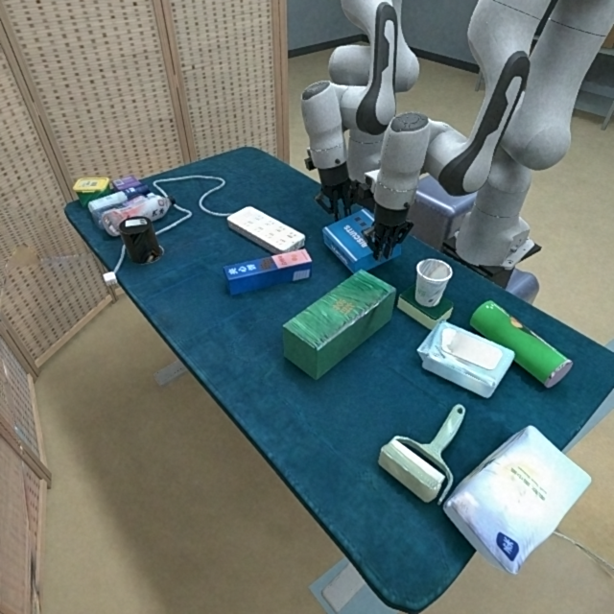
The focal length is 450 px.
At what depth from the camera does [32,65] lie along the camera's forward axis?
56.79 inches

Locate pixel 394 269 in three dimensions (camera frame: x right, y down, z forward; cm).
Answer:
(22.7, -9.8, 115.6)

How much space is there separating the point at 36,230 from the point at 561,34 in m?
1.687

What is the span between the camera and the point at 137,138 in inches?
69.36

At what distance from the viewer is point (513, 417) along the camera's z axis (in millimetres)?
838

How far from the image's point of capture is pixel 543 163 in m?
0.902

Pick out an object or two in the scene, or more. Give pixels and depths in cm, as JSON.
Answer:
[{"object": "green box", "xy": [320, 323], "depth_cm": 88.1}, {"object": "green chips can", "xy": [485, 319], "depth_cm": 94.6}, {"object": "light blue wipes pack", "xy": [487, 368], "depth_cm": 85.6}]

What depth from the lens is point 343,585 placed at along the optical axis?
4.117ft

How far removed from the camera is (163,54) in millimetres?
1632

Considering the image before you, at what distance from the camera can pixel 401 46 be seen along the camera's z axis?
1.192 metres

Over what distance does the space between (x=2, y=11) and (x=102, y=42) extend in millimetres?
284

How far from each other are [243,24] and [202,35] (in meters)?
0.182

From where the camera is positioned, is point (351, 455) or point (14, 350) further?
point (14, 350)

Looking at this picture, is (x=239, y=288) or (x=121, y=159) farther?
(x=121, y=159)

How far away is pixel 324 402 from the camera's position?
86.0cm

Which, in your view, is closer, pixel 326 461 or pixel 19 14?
pixel 326 461

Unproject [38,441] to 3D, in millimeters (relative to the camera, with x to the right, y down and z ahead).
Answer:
(-923, 464, 1536)

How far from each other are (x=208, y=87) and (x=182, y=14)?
0.268 m
